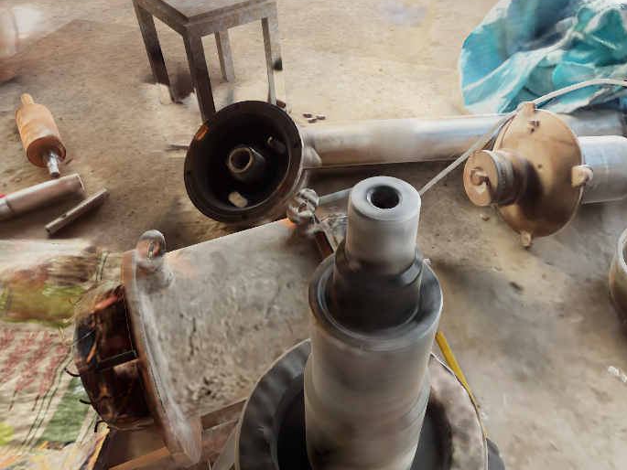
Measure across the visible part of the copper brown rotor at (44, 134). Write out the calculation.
Real size ≈ 8.0 cm
Opposite edges: (23, 143), (57, 129)
Size in pixels = √((57 − 23)² + (143 − 129)²) = 37 px
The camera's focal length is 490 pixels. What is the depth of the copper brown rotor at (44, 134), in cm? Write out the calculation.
Depth = focal length × real size ÷ size in pixels = 490 × 8.0 ÷ 37 = 105.9 cm
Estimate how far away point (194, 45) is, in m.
1.050
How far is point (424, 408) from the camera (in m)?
0.163
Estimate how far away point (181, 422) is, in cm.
57.4
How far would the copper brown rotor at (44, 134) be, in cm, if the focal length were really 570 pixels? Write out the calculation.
Depth = focal length × real size ÷ size in pixels = 570 × 8.0 ÷ 37 = 123.2 cm
